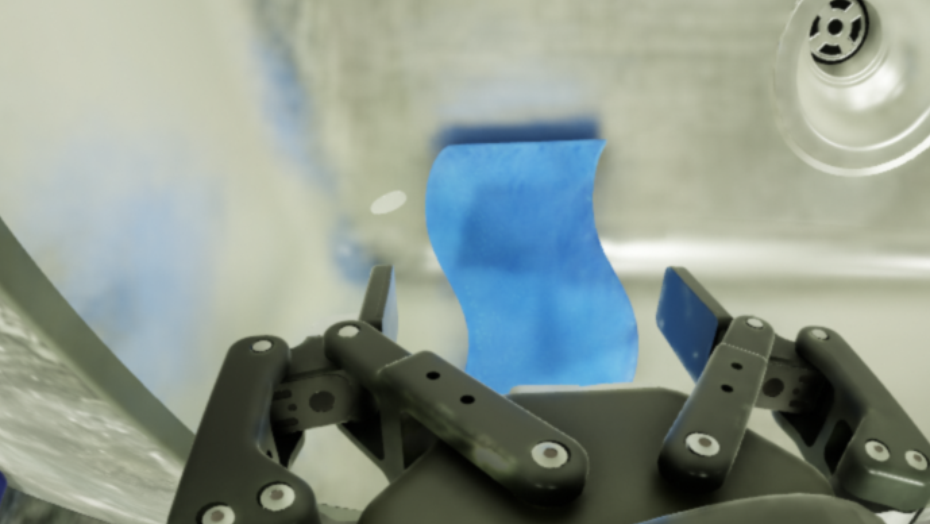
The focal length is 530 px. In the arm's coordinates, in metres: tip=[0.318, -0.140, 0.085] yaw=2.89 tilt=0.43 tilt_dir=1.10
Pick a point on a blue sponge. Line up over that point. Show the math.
Blue sponge: at (524, 318)
Going straight down, the gripper lands at: (526, 192)
Error right in the picture ≈ 0.002 m
Error up in the picture ≈ -0.028 m
Picture right, in the arm's axes = (cos(yaw), sin(yaw)) = (cos(2.89), sin(2.89)) = (-0.969, 0.249)
Picture up, in the arm's axes = (-sin(yaw), cos(yaw)) = (-0.249, -0.969)
Move = error right × picture right + error up × picture up = 0.002 × (-0.969, 0.249) + (-0.028) × (-0.249, -0.969) = (0.005, 0.028) m
Target = tip + move = (0.318, -0.140) + (0.005, 0.028) = (0.323, -0.112) m
Length of the move = √(0.005² + 0.028²) = 0.028 m
Lined up before moving (within 0.02 m)? 0.028 ≥ 0.02, so no
